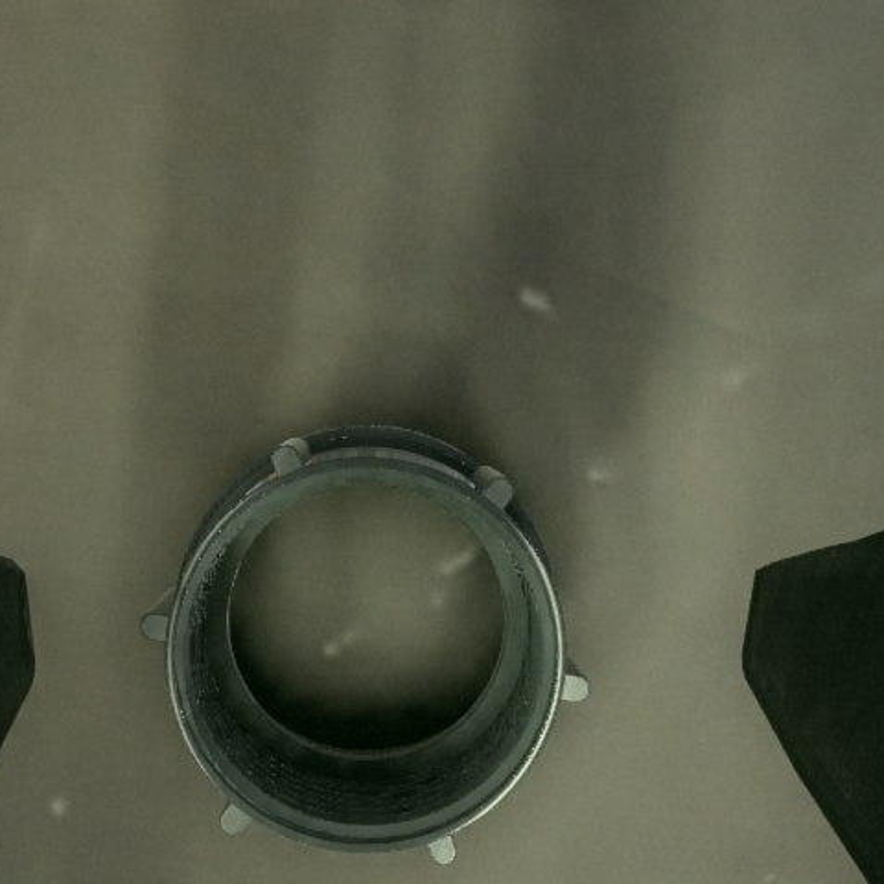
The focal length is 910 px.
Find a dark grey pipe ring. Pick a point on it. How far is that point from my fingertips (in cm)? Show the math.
Where the fingertips would meet: pixel (393, 549), depth: about 9.7 cm
Dark grey pipe ring: pixel (441, 787), depth: about 12.5 cm
Ahead = object depth - fingertip depth = 12.5 - 9.7 = 2.8 cm
Right of the fingertips: about 0.7 cm
Down from the fingertips: about 3.6 cm
Straight-line distance = sqrt(ahead^2 + right^2 + down^2) = sqrt(2.8^2 + 0.7^2 + 3.6^2) = 4.6 cm
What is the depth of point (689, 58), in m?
0.14
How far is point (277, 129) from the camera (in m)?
0.14
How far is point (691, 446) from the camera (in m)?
0.15
